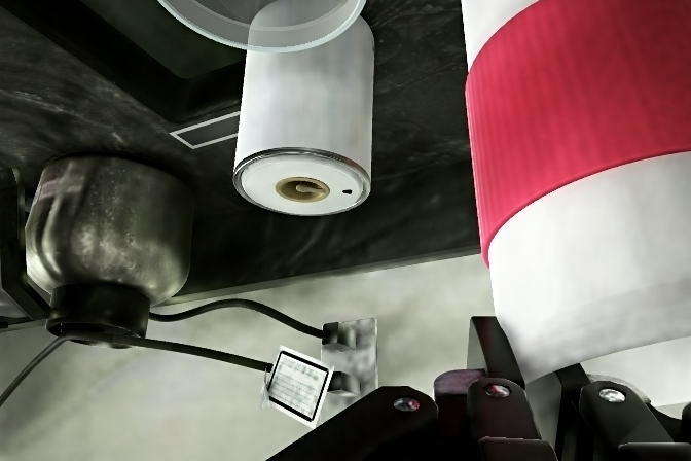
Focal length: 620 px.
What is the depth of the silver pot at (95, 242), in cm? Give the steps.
Actual span ≈ 16.9 cm
Edge pixels: (94, 322), (98, 151)
Span in the image = √((98 - 94)² + (322 - 151)²) = 171 px
Depth = focal length × actual span / span in the image = 620 × 16.9 / 171 = 61.3 cm
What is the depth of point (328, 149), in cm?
38.7
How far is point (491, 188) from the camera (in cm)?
16.4
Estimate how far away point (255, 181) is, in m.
0.41
